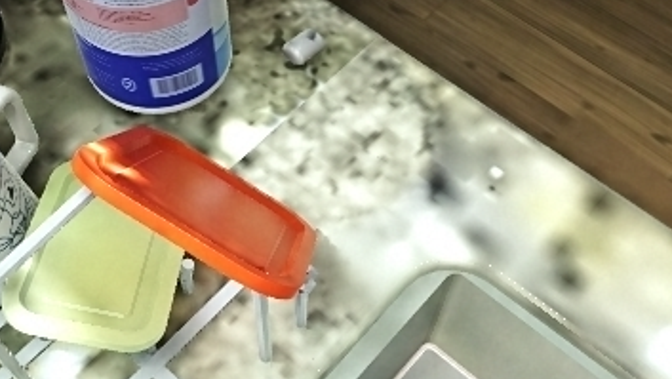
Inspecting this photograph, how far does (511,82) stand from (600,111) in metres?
0.193

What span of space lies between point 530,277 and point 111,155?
278 mm

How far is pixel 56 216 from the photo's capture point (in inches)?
15.76

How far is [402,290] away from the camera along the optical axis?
548 mm

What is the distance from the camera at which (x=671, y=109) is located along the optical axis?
1.729 m

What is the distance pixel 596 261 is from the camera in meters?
0.550

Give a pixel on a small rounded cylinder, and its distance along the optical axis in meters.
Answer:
(303, 52), 0.613 meters

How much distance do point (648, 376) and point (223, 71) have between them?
353mm

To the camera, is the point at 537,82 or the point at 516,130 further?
the point at 537,82

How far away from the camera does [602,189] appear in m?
0.580

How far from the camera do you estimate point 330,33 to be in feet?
2.113

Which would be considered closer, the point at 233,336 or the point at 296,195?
the point at 233,336

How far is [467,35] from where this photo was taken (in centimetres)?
181.1

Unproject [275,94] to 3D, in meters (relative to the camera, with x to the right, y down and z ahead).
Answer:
(-0.045, -0.070, 0.611)

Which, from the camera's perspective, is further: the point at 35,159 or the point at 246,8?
the point at 246,8

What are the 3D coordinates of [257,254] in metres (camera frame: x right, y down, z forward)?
(-0.041, 0.034, 0.434)

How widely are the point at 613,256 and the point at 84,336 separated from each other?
341 millimetres

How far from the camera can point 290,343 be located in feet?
1.679

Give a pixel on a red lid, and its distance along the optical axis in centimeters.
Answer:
(276, 239), 48.0 centimeters
